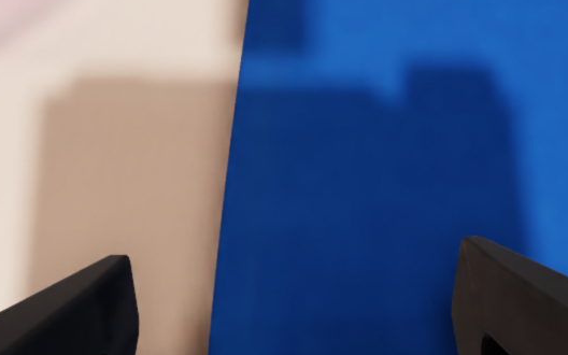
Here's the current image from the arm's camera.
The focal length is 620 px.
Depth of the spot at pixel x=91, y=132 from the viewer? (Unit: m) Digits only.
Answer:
0.146
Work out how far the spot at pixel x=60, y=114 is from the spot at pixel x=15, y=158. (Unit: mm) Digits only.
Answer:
14
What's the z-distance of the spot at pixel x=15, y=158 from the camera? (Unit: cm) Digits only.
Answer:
14.4
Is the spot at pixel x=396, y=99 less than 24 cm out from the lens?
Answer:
yes
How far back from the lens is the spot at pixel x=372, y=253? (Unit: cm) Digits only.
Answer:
12.8
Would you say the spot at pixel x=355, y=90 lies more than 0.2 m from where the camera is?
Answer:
no
